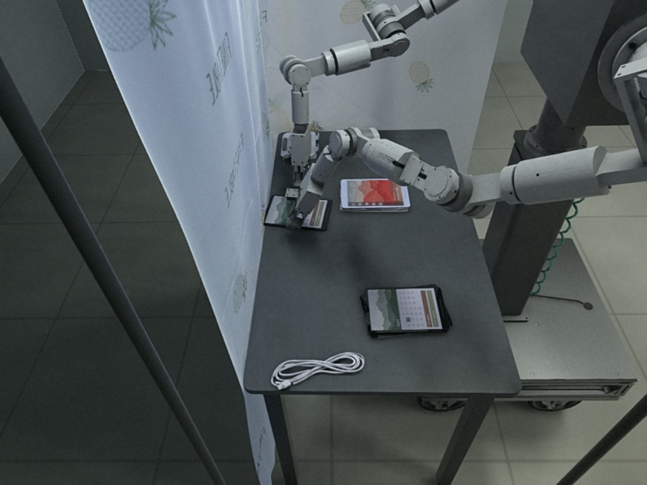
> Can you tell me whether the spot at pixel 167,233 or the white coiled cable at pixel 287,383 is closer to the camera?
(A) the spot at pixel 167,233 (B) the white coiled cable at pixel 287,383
B
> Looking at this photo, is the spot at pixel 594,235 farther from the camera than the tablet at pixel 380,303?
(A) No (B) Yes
B
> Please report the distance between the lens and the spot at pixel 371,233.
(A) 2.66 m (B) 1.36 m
B
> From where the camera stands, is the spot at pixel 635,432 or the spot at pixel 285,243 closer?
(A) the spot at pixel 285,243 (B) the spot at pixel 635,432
A
